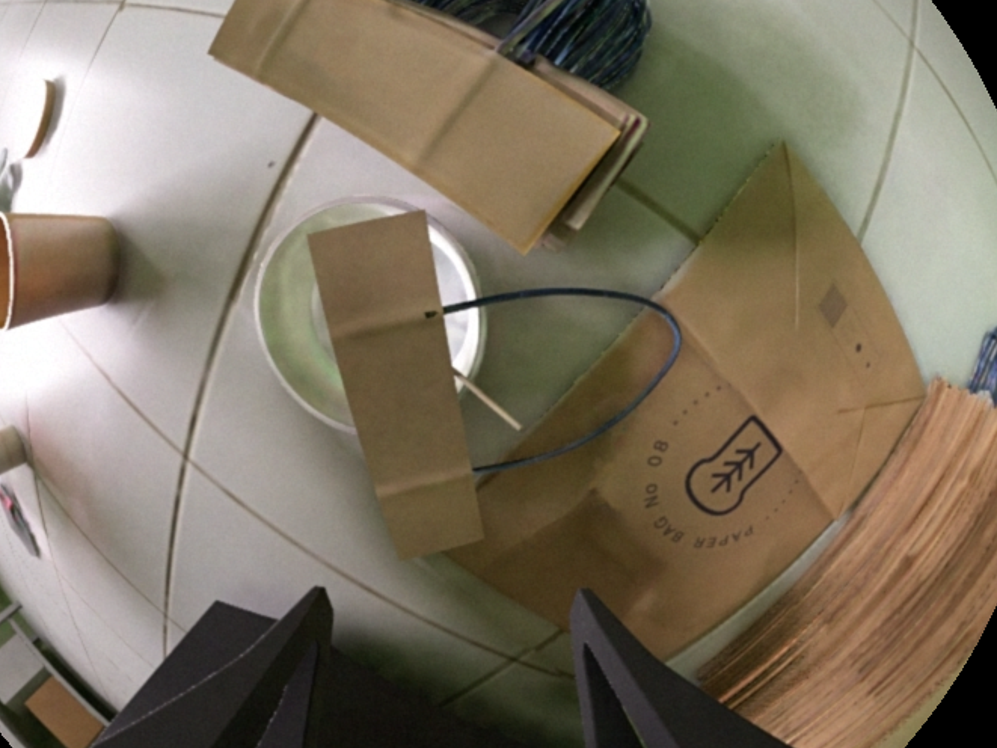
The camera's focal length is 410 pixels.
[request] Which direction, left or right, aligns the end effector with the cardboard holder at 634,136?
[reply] right
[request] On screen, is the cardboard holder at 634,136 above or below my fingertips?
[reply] above
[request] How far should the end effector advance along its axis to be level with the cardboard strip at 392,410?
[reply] approximately 81 millimeters
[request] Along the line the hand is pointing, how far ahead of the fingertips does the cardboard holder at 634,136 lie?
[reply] approximately 55 millimeters
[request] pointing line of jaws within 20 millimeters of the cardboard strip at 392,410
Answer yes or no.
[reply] no
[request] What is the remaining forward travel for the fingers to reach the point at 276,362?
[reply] approximately 103 millimeters
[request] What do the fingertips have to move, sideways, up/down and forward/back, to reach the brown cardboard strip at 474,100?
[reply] right: 7 millimeters, up: 129 millimeters, forward: 55 millimeters
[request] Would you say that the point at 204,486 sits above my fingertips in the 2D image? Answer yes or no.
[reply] yes
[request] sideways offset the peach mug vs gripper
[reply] left: 265 millimeters
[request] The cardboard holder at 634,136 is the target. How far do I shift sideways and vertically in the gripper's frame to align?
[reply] right: 55 millimeters, up: 122 millimeters
